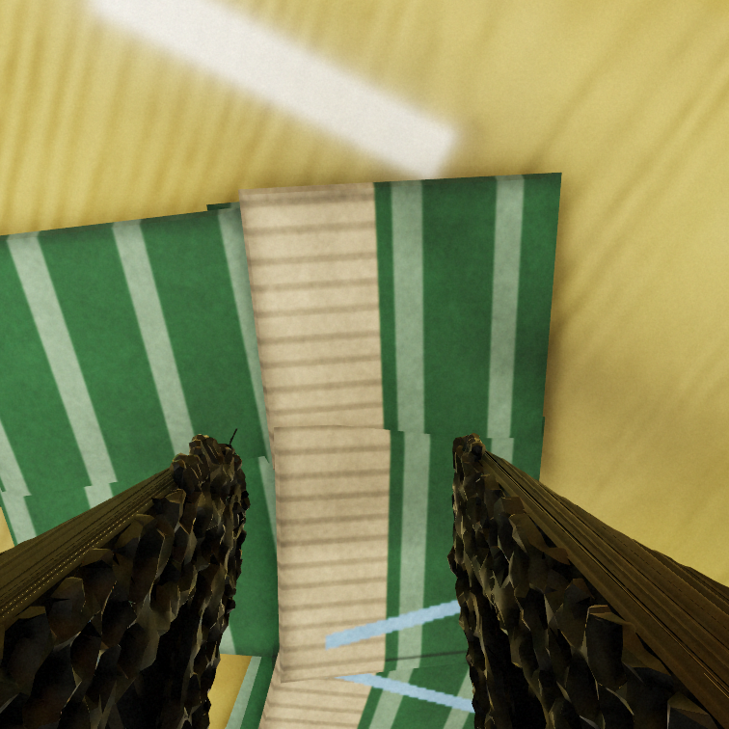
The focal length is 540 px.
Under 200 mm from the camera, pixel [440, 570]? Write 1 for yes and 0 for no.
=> 1
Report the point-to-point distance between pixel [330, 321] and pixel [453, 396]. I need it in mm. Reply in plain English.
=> 41 mm
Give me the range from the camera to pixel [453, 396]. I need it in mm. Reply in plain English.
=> Looks like 153 mm.
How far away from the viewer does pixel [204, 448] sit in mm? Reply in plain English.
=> It's 67 mm away.
